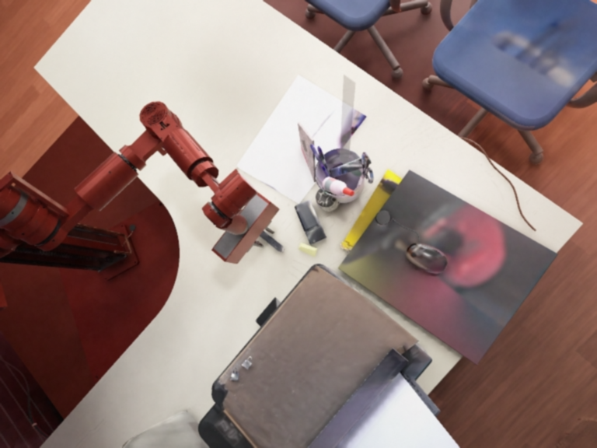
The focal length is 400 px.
Operator: Any idea how far the blue chair @ column 354, row 22 is from the spot at column 182, row 351 in metres?
Robot: 1.23
Operator: how far the printer @ column 420, row 359 from the spot at column 328, row 429
Use metres.
Robot: 0.22
Operator: How far away from the viewer does the printer @ column 420, row 359 sit in metres?
Robot: 0.78
Operator: Which one is deeper in the image, the spot at column 42, row 401 or the blue chair @ column 354, row 22?
Robot: spot at column 42, row 401
Operator: Which has the larger distance to the camera, the spot at column 64, row 95 or the spot at column 182, row 351?
Robot: spot at column 64, row 95
Operator: How much distance separates the camera from the spot at column 125, row 88 in metres?
Robot: 1.25
Operator: For my depth test, please say which of the spot at column 328, row 429 and the spot at column 300, row 174 is the farther object.
Robot: spot at column 300, row 174
